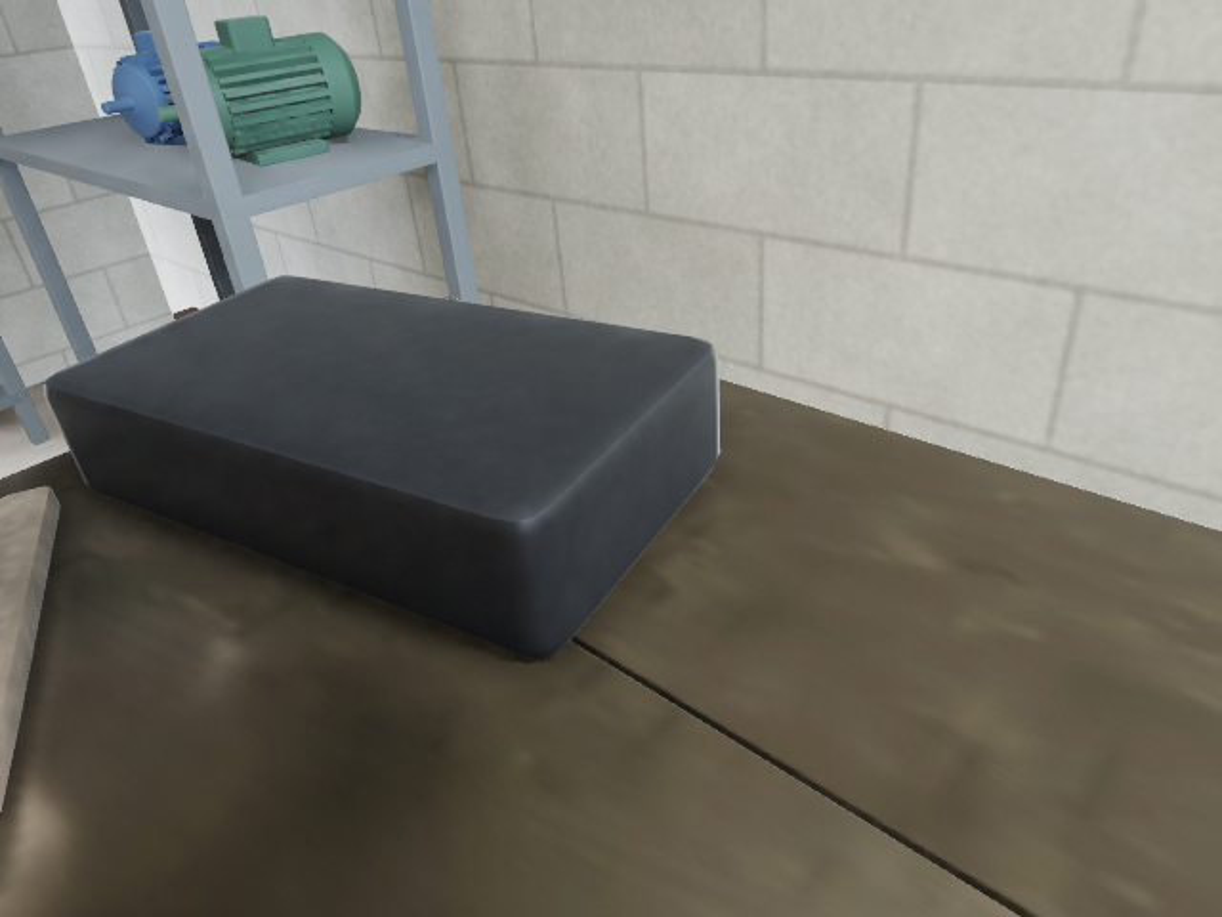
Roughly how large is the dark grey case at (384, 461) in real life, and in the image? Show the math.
Actual size ≈ 22.4 cm
Endpoints: (49, 410), (681, 507)
Size in the image = sqrt((681 - 49)^2 + (507 - 410)^2) = 639 px
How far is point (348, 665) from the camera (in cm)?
24.3
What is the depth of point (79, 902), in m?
0.188
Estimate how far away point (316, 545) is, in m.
0.263
